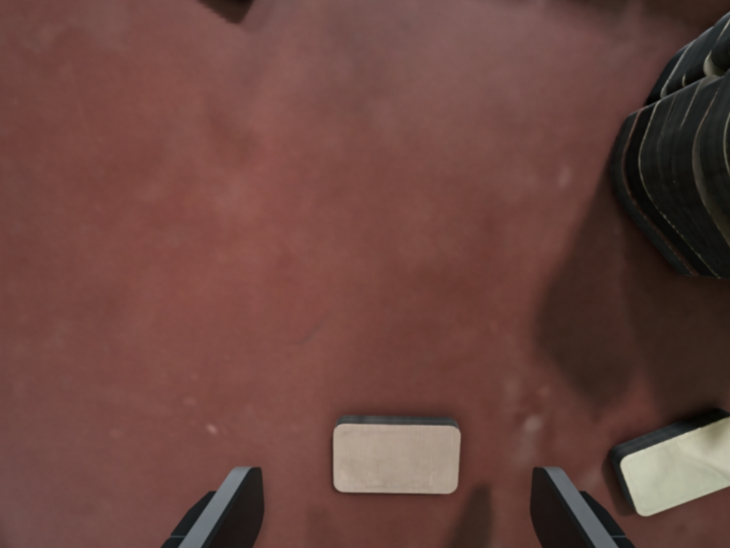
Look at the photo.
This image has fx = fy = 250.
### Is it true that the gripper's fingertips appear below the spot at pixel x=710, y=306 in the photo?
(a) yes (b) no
(a)

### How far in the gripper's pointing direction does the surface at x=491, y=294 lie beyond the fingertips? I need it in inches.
0.6 inches

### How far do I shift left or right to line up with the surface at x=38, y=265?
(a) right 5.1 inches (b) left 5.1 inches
(b)

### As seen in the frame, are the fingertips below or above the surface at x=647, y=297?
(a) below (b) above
(a)

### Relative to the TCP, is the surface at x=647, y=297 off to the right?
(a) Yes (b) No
(a)

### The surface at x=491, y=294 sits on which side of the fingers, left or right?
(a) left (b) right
(b)

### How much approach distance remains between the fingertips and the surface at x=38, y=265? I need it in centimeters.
1.4 centimeters

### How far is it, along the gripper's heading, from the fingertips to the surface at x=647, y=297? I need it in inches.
0.6 inches

